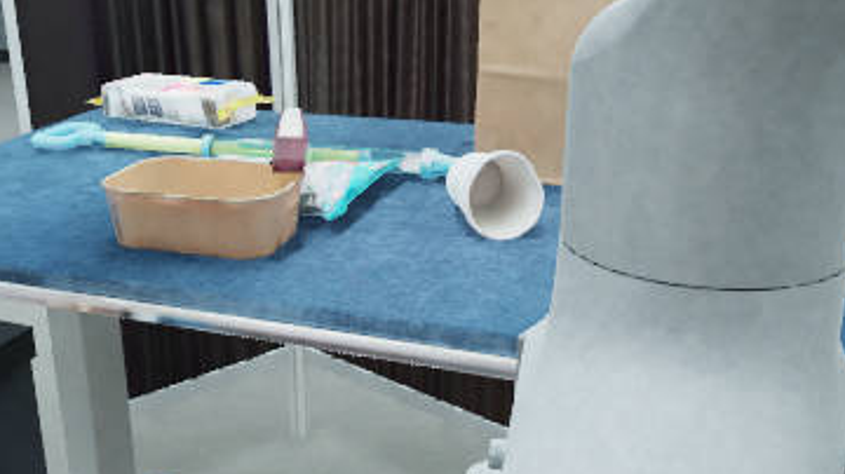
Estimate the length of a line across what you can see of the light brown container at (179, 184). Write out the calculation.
True size ≈ 16.2 cm
Opposite edges: (108, 199), (297, 213)
Size in the image = √((297 - 108)² + (213 - 199)²) = 190 px
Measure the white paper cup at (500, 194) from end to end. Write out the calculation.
True size ≈ 8.8 cm
Opposite edges: (471, 152), (525, 230)
Size in the image = √((525 - 471)² + (230 - 152)²) = 95 px
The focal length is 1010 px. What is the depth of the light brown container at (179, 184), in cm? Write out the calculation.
Distance from the camera = focal length × true size / size in the image = 1010 × 16.2 / 190 = 86.1 cm
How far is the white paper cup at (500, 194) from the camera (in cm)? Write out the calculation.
Distance from the camera = focal length × true size / size in the image = 1010 × 8.8 / 95 = 93.6 cm
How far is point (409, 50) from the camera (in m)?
1.518
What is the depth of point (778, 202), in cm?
34.3
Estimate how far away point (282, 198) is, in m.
0.841
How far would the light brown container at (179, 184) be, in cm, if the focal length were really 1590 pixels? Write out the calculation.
Distance from the camera = focal length × true size / size in the image = 1590 × 16.2 / 190 = 135.6 cm
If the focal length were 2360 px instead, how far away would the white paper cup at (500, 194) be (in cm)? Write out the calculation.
Distance from the camera = focal length × true size / size in the image = 2360 × 8.8 / 95 = 218.6 cm
